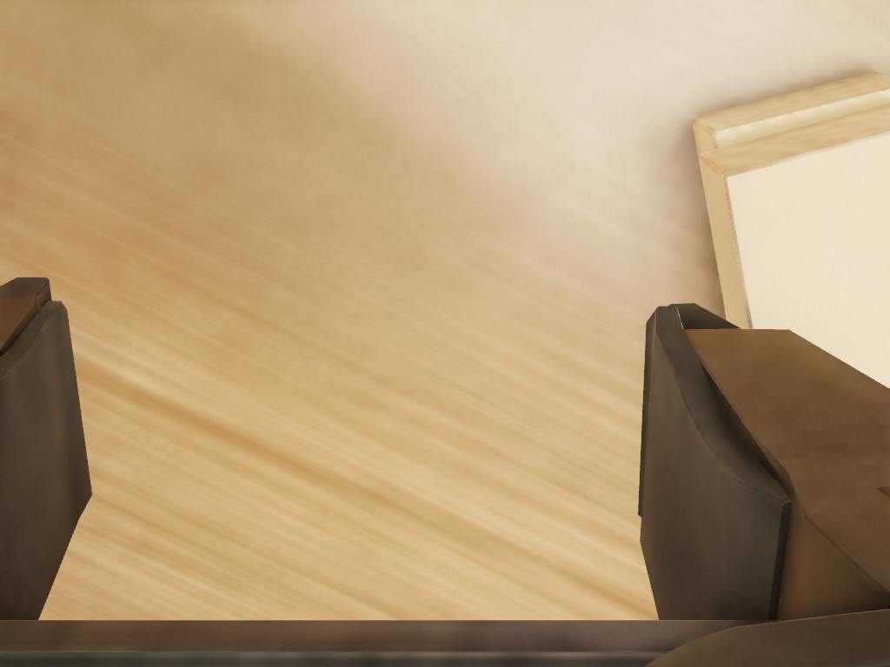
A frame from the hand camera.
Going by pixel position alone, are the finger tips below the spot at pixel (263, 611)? no
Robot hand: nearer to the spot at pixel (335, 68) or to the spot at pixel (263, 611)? the spot at pixel (335, 68)
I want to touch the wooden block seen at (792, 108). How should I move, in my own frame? 5.9 cm right, 1.7 cm up, 6.7 cm forward
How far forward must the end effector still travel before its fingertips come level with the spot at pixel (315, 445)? 8.0 cm
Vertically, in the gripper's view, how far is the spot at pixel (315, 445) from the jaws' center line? 4.4 cm down
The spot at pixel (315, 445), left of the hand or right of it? left
